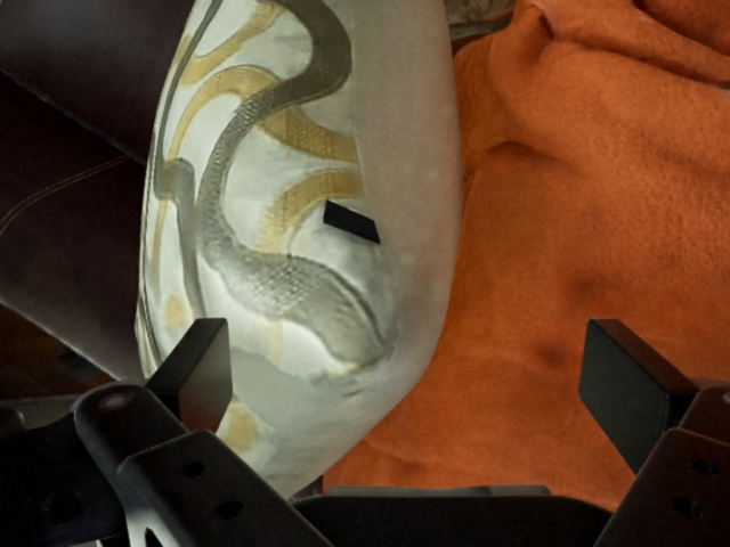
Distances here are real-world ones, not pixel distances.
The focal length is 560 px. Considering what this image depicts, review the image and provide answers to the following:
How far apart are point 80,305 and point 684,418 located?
58.3 centimetres

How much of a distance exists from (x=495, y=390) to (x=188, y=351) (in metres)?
0.257

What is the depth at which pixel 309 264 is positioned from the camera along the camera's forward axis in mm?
192

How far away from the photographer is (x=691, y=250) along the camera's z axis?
0.934 ft

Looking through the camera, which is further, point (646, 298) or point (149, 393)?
point (646, 298)

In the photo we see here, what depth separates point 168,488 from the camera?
0.064 m

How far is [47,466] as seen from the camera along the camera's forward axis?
84mm

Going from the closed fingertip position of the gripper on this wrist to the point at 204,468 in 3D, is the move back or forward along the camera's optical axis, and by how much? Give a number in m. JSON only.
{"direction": "back", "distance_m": 0.081}

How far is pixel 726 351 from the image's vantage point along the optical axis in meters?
0.252

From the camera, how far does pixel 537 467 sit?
0.331m

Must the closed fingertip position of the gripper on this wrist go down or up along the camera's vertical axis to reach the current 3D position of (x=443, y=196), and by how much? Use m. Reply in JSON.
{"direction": "up", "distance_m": 0.055}

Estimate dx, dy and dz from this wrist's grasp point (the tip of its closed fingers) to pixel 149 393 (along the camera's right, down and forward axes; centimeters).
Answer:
(-4.5, 0.4, -5.7)

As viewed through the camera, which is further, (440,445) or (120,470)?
(440,445)

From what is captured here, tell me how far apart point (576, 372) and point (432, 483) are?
0.147 m

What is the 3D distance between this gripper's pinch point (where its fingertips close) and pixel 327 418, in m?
0.140

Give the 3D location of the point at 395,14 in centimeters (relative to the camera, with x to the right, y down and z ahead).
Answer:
(1.8, -15.5, 33.7)

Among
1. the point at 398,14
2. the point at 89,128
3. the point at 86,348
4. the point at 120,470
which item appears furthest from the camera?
the point at 89,128

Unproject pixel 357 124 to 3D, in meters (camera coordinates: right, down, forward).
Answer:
(-0.003, -0.068, 0.256)

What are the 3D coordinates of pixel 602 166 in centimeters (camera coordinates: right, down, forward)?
(12.8, -5.7, 30.3)

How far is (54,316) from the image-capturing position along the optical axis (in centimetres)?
57.4

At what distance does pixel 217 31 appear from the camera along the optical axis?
1.063 feet

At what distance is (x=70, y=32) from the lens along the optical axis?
67.4cm

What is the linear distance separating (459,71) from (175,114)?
0.826ft

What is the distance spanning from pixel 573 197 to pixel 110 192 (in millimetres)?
537

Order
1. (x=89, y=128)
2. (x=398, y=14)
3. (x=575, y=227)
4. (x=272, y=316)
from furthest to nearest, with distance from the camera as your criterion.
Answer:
(x=89, y=128)
(x=398, y=14)
(x=575, y=227)
(x=272, y=316)

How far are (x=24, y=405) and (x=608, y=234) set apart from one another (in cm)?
159.6

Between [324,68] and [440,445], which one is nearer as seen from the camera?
[324,68]
